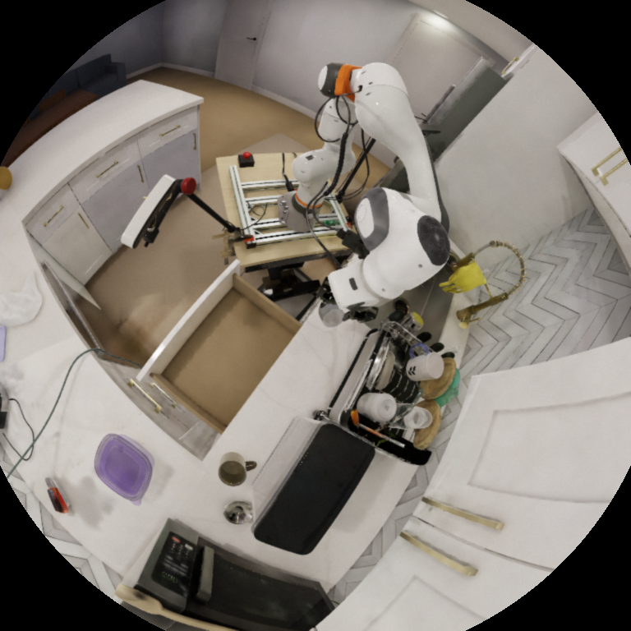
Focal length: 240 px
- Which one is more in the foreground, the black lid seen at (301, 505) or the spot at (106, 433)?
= black lid seen at (301, 505)
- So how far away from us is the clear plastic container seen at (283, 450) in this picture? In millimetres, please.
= 508
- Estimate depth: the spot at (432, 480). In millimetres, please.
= 313
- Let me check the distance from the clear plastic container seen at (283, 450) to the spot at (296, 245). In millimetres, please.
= 817
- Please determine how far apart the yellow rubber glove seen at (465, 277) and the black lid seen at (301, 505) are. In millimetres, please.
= 949
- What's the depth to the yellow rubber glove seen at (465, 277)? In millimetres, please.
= 840
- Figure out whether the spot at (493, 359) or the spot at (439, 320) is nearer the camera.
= spot at (493, 359)
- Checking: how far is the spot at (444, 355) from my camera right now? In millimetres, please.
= 725
